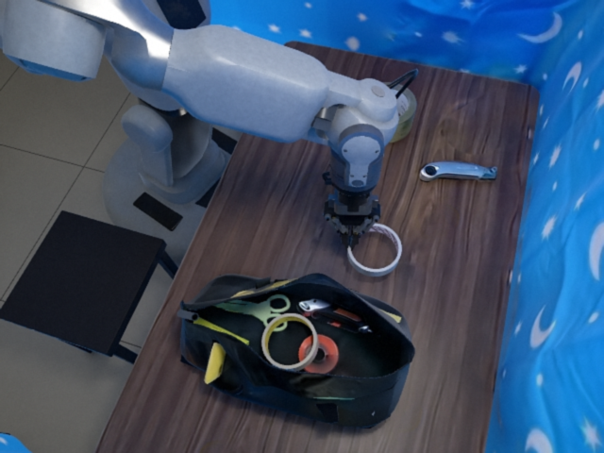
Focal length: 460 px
<question>distance camera the spot at pixel (54, 283)
Report lengths in inches.</question>
<answer>47.2</answer>
<question>Give the depth of the red tape roll at (331, 361) relative to the camera. Report lengths in inches.</question>
<answer>30.8</answer>
<question>Check if the white tape roll at (381, 273) is closer to camera than the utility knife at (462, 171). Answer yes or no.</question>
<answer>yes</answer>
<question>Guess how far the green scissors at (230, 306) is from the lens. Report lengths in inches.</question>
<answer>33.2</answer>
